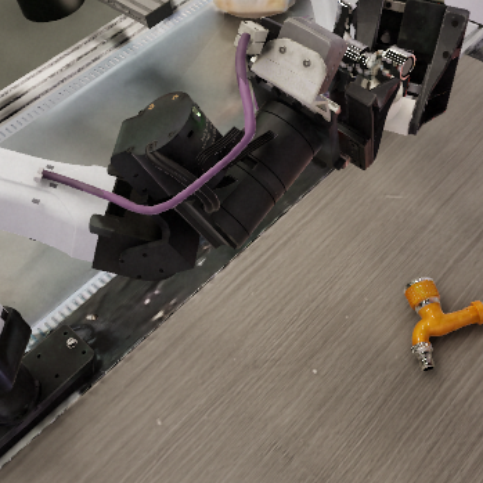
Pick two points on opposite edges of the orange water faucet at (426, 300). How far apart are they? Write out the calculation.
True span ≈ 7.3 cm
Opposite edges: (410, 281), (452, 330)
Apparent span = √((452 - 410)² + (330 - 281)²) = 65 px
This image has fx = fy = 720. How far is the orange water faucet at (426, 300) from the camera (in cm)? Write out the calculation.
Depth = focal length · true span / apparent span = 720 · 7.3 / 65 = 80.9 cm
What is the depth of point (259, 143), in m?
0.524
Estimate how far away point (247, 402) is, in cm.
83.2
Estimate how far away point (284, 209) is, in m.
1.017
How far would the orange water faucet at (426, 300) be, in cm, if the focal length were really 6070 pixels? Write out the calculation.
Depth = focal length · true span / apparent span = 6070 · 7.3 / 65 = 681.7 cm
